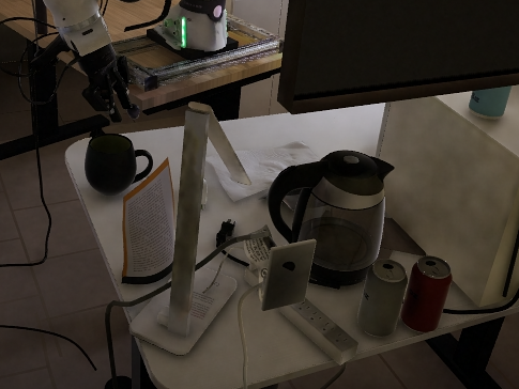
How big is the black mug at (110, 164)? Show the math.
True span ≈ 14.0 cm
Edges: (84, 164), (153, 164)
Apparent span = 153 − 84 = 69 px
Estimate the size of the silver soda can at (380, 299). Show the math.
True span ≈ 12.9 cm
Edges: (372, 335), (391, 259)
Apparent span = √((391 − 372)² + (335 − 259)²) = 78 px
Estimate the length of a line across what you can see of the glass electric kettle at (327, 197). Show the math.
True span ≈ 22.9 cm
Edges: (314, 274), (336, 150)
Apparent span = √((336 − 314)² + (274 − 150)²) = 126 px
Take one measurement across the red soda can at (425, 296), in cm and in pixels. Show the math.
True span ≈ 13.0 cm
Edges: (415, 331), (437, 257)
Apparent span = √((437 − 415)² + (331 − 257)²) = 77 px
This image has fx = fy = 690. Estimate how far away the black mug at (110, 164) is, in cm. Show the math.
Distance = focal length × true span ÷ apparent span = 690 × 14.0 ÷ 69 = 140.0 cm
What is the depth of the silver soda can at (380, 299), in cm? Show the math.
Distance = focal length × true span ÷ apparent span = 690 × 12.9 ÷ 78 = 114.1 cm
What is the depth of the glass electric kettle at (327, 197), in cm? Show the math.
Distance = focal length × true span ÷ apparent span = 690 × 22.9 ÷ 126 = 125.4 cm
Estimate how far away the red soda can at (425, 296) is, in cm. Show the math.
Distance = focal length × true span ÷ apparent span = 690 × 13.0 ÷ 77 = 116.5 cm
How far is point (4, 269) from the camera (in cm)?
231.9
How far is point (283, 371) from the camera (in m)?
1.074
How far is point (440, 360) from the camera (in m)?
2.129
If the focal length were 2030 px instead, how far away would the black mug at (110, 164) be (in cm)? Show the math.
Distance = focal length × true span ÷ apparent span = 2030 × 14.0 ÷ 69 = 411.9 cm
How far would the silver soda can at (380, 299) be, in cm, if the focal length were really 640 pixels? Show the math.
Distance = focal length × true span ÷ apparent span = 640 × 12.9 ÷ 78 = 105.8 cm
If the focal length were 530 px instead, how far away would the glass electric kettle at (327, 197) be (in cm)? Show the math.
Distance = focal length × true span ÷ apparent span = 530 × 22.9 ÷ 126 = 96.3 cm
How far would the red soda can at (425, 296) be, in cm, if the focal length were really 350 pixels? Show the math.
Distance = focal length × true span ÷ apparent span = 350 × 13.0 ÷ 77 = 59.1 cm
